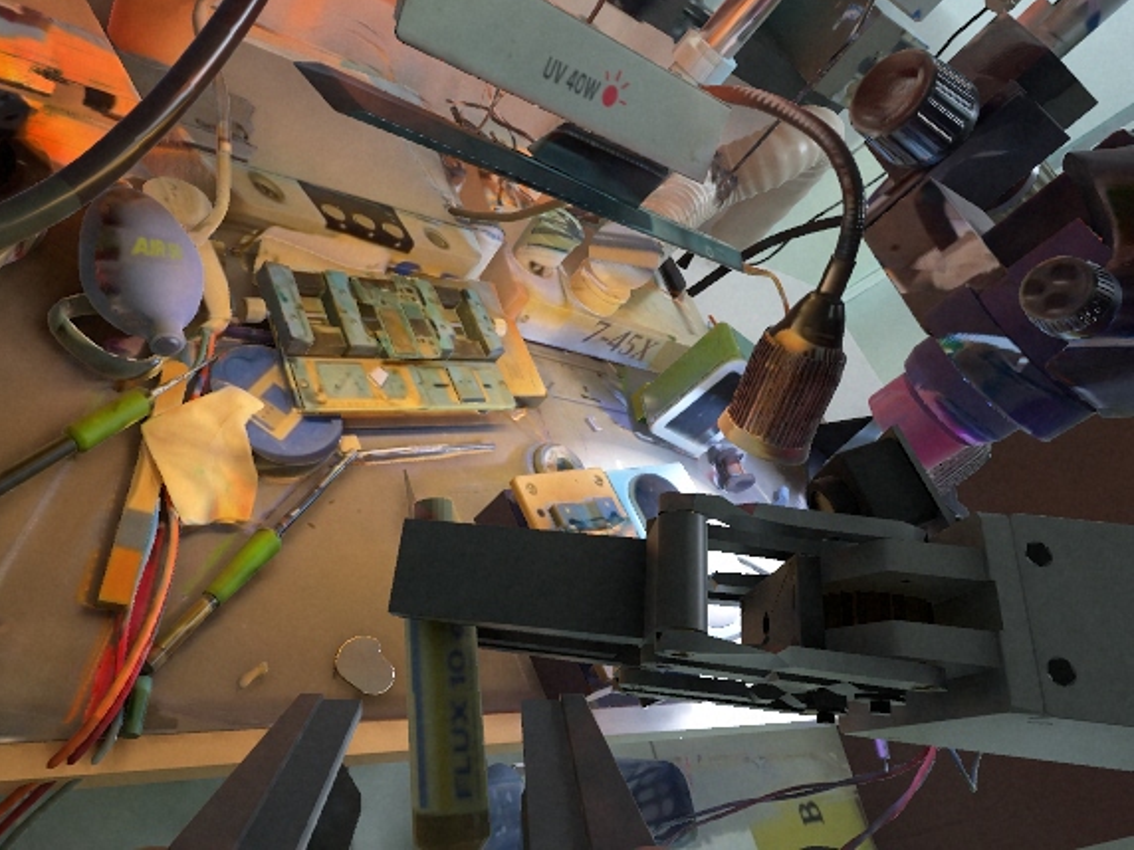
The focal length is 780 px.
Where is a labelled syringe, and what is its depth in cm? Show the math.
Pixel: (453, 732)
Endpoints: (408, 735), (483, 732)
Size in pixels = sqrt((483 - 408)^2 + (735 - 732)^2) = 75 px
True size: about 1.8 cm
Depth = focal length * true size / size in pixels = 780 * 1.8 / 75 = 18.7 cm
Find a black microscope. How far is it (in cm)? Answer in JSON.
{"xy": [1055, 300], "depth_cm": 32.1}
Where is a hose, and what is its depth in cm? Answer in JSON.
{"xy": [42, 207], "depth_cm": 33.8}
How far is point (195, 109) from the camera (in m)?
0.486
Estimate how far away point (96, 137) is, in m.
0.424
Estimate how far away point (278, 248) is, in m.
0.485
